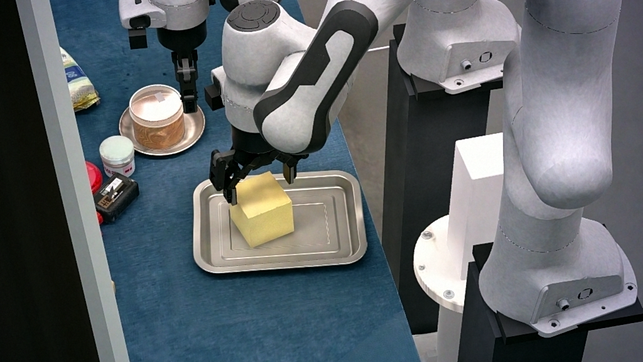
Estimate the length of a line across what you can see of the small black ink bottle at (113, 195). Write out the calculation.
Real size ≈ 5.0 cm
Endpoints: (103, 185), (126, 208)
Apparent size = sqrt((126 - 103)^2 + (208 - 185)^2) = 33 px
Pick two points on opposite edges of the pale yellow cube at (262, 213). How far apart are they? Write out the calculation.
Real size ≈ 9.6 cm
Endpoints: (249, 179), (273, 239)
Apparent size = sqrt((273 - 249)^2 + (239 - 179)^2) = 65 px
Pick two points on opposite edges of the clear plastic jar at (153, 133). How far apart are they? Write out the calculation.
Real size ≈ 8.1 cm
Endpoints: (134, 136), (185, 129)
Apparent size = sqrt((185 - 134)^2 + (136 - 129)^2) = 51 px
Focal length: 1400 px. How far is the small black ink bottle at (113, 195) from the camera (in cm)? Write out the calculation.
Depth = focal length * real size / apparent size = 1400 * 5.0 / 33 = 212.1 cm
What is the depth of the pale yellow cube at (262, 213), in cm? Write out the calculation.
Depth = focal length * real size / apparent size = 1400 * 9.6 / 65 = 206.8 cm
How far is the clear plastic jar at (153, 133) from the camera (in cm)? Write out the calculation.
Depth = focal length * real size / apparent size = 1400 * 8.1 / 51 = 222.4 cm
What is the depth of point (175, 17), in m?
2.014
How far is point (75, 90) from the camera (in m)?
2.239
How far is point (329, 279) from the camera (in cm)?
203.3
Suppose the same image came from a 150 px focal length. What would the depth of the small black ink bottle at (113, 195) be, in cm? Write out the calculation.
Depth = focal length * real size / apparent size = 150 * 5.0 / 33 = 22.7 cm
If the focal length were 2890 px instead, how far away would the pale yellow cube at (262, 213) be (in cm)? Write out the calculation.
Depth = focal length * real size / apparent size = 2890 * 9.6 / 65 = 426.8 cm
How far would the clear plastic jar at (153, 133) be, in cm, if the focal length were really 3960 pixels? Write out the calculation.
Depth = focal length * real size / apparent size = 3960 * 8.1 / 51 = 628.9 cm
